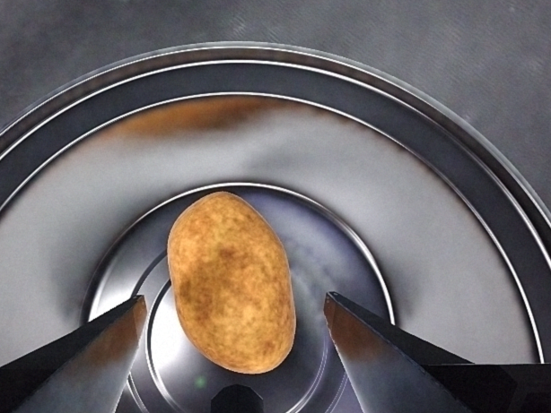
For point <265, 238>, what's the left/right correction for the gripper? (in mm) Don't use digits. fourteen millimetres to the right
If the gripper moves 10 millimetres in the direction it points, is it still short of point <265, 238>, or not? yes
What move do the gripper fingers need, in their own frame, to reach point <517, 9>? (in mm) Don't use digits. two hundred forty millimetres to the right, one hundred fifty-six millimetres up, two hundred eight millimetres forward
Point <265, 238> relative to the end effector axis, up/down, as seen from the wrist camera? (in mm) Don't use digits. eighteen millimetres up
